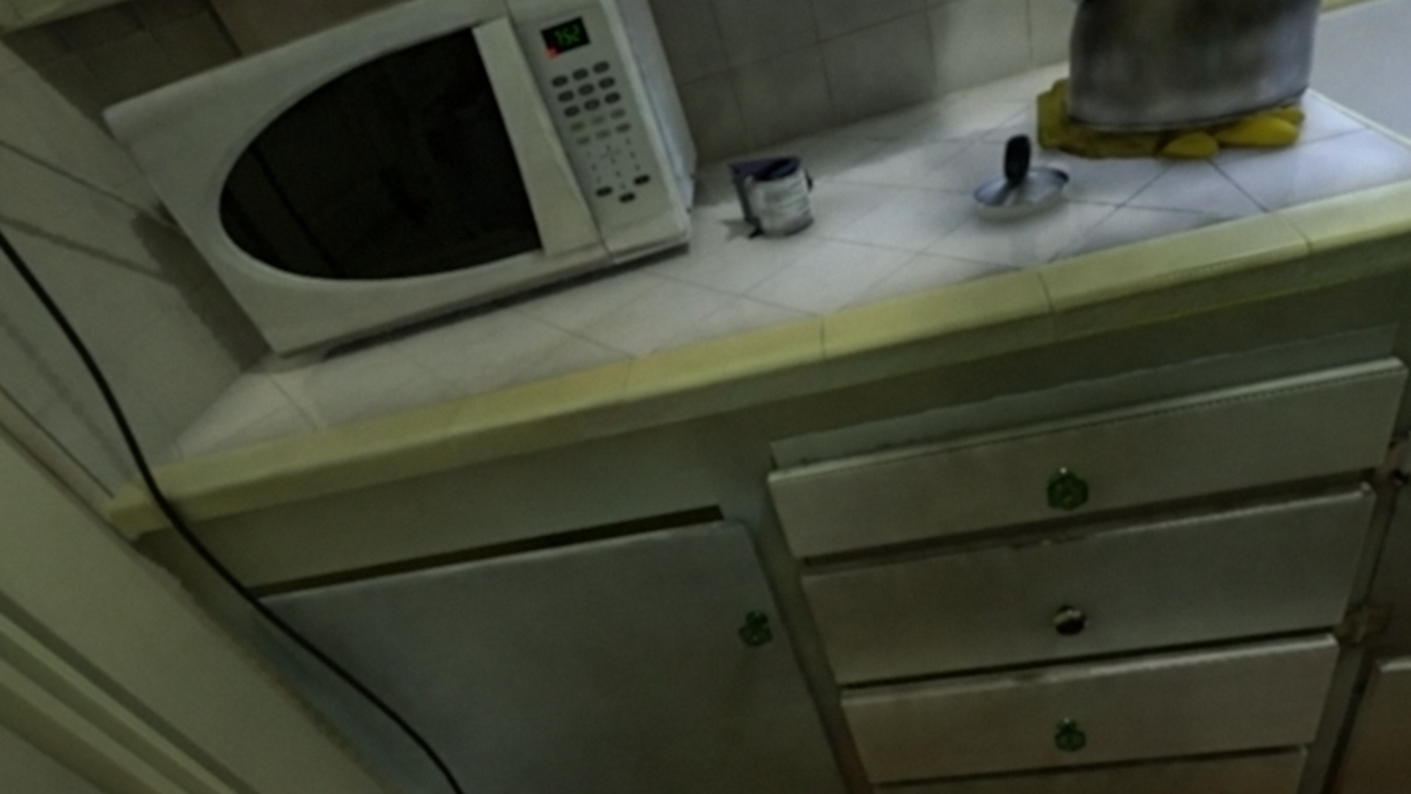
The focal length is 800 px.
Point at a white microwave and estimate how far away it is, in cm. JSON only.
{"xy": [571, 131], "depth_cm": 70.7}
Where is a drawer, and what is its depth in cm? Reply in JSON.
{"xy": [1048, 475], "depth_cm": 61.6}
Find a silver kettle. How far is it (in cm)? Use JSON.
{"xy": [1182, 28], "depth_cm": 60.2}
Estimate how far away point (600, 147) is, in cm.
71.7
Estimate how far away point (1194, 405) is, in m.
0.570
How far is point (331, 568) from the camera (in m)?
0.765
